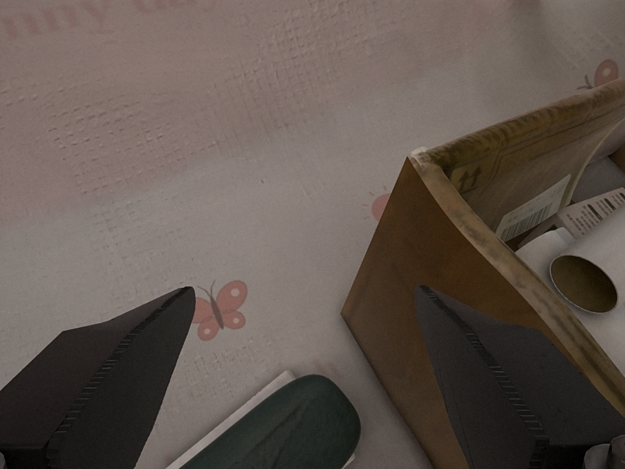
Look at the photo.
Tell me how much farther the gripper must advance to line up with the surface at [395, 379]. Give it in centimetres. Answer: 16.0 centimeters.
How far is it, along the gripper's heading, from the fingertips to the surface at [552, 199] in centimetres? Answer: 22.8 centimeters.
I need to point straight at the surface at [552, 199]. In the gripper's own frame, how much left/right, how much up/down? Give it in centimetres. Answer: Right: 18.8 centimeters, down: 2.8 centimeters.
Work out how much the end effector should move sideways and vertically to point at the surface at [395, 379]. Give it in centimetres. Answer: Right: 6.0 centimeters, down: 14.2 centimeters.
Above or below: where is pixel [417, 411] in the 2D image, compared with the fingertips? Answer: Below.
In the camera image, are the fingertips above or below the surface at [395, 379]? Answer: Above.
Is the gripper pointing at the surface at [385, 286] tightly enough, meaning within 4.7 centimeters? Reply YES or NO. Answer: NO.
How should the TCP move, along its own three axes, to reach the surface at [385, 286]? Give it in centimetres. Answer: Right: 4.7 centimeters, down: 6.3 centimeters, forward: 14.4 centimeters.
